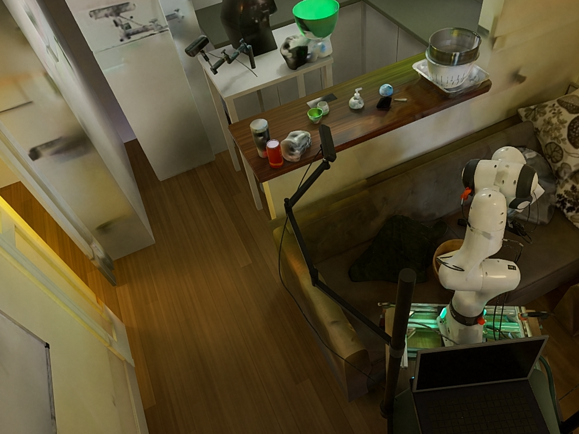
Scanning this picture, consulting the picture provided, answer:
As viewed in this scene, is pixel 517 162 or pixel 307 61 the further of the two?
pixel 307 61

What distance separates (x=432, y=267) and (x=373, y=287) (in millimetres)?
333

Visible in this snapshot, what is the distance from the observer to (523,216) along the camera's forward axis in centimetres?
235.9

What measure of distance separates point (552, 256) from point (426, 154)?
847mm

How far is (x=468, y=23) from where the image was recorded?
2.881 m

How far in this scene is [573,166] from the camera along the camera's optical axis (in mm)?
2294

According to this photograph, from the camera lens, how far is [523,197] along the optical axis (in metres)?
1.294

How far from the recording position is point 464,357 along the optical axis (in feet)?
3.964

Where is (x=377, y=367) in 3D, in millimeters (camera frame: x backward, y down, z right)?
(-2005, 705, 414)

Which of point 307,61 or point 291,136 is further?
point 307,61

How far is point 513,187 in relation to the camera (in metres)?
1.286

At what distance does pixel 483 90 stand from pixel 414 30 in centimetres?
97.6

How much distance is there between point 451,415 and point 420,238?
1166mm

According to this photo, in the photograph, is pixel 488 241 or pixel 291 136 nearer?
pixel 488 241

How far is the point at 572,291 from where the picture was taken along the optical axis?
222.4cm

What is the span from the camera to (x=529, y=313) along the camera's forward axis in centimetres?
164.1

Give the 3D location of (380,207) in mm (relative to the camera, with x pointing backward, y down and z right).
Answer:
(-2309, -50, 490)

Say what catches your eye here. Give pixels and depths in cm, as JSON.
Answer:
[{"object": "dark blanket", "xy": [417, 249], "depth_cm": 229.8}, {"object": "laptop computer", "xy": [467, 429], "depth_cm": 124.8}, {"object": "metal mixing bowl", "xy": [452, 50], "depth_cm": 218.3}]
